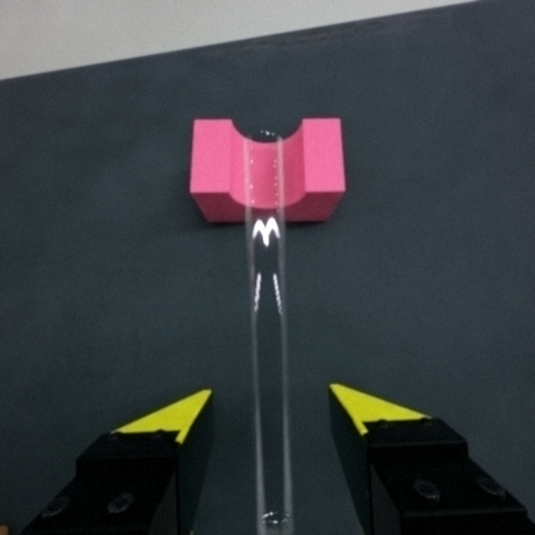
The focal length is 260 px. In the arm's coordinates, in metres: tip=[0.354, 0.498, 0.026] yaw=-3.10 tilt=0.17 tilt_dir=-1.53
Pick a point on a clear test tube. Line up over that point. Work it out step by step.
Clear test tube: at (269, 430)
Spot straight below the gripper: (271, 402)
Offset right in the image: about -0.002 m
Offset up in the image: about -0.013 m
Image right, in the arm's axes = (cos(yaw), sin(yaw)) = (cos(-3.10), sin(-3.10)) = (-0.999, -0.042)
Image up, in the arm's axes = (-sin(yaw), cos(yaw)) = (0.042, -0.999)
Move = offset right * image right + offset up * image up = -0.002 * (-0.999, -0.042) + (-0.013) * (0.042, -0.999) = (0.001, 0.013) m
Target = tip + move = (0.354, 0.498) + (0.001, 0.013) = (0.355, 0.511) m
Length of the move = sqrt(0.001^2 + 0.013^2) = 0.013 m
Already lined up (within 0.02 m)? 0.013 < 0.02, so yes
